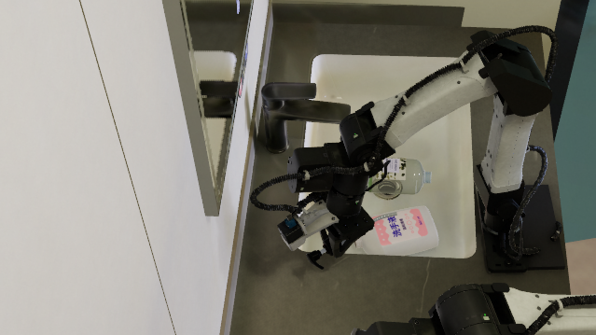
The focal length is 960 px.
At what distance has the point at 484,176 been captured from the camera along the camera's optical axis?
1.610m

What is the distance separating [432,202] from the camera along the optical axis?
1936 mm

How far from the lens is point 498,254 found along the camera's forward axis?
5.519ft

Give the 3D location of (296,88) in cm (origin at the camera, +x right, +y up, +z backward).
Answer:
(-0.3, 14.6, -176.8)

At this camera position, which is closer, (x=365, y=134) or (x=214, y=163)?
(x=214, y=163)

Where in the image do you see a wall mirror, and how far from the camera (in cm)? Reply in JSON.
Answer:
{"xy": [207, 71], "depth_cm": 126.7}

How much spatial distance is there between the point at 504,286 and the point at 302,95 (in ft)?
2.596

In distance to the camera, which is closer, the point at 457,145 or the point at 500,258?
the point at 500,258

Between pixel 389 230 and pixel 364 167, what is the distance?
17.25 inches

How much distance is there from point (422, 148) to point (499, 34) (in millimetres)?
675

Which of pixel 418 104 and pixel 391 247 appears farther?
pixel 391 247

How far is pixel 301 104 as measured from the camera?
179.2cm

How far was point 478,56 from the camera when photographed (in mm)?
1387

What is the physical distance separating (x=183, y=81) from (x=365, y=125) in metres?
0.359

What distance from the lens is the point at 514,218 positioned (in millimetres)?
1579

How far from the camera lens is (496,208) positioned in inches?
63.45

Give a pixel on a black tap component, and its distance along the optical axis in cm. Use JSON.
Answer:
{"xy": [293, 93], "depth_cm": 175.9}

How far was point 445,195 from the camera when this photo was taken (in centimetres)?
193.9

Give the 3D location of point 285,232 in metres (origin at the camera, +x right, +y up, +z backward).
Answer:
(-0.019, -0.103, -1.518)
